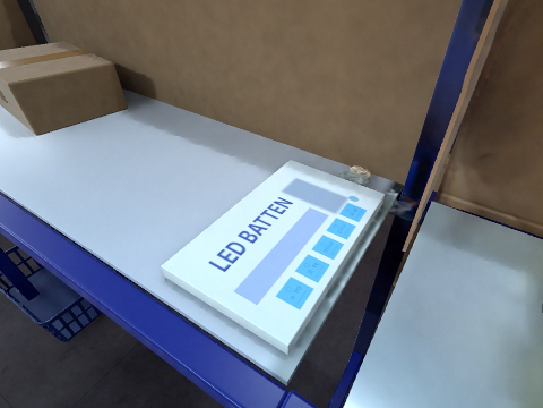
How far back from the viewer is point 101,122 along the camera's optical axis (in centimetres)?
75.9

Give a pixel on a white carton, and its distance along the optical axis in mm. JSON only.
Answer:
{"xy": [244, 256], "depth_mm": 408}

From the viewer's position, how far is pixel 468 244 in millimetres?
439

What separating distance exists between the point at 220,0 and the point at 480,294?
64.5cm

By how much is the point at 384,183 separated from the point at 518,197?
0.21 m

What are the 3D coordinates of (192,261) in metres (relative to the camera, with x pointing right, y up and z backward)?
(-0.097, -0.072, -0.405)

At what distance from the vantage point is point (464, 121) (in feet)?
1.42

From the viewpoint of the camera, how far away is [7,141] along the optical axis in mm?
696

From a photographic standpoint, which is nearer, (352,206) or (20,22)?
(352,206)

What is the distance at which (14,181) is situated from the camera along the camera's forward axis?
23.03 inches

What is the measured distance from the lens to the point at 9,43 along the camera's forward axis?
37.26 inches

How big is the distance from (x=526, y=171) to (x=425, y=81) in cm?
20.1

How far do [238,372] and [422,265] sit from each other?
0.898ft

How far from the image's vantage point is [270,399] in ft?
1.02

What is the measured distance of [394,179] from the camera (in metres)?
0.56

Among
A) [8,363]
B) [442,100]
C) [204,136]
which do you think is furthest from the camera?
[8,363]

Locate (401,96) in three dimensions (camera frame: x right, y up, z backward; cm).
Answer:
(20.9, 17.2, -47.7)

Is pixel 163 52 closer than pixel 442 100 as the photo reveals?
No
